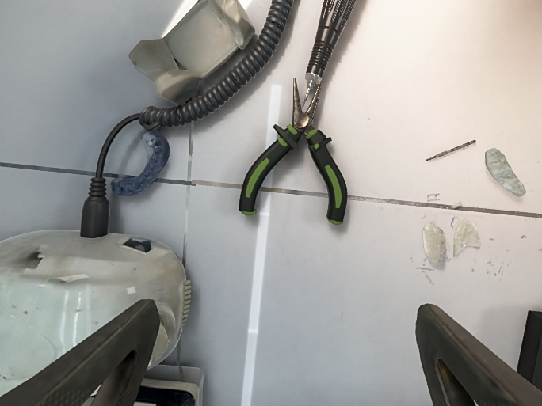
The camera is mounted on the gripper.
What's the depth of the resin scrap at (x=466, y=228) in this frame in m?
~0.205 meters
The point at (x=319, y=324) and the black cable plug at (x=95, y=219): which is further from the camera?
the point at (x=319, y=324)
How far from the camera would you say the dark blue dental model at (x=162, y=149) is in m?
~0.198 meters
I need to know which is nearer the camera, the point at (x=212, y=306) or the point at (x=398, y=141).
the point at (x=398, y=141)
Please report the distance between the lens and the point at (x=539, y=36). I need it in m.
~0.176 meters
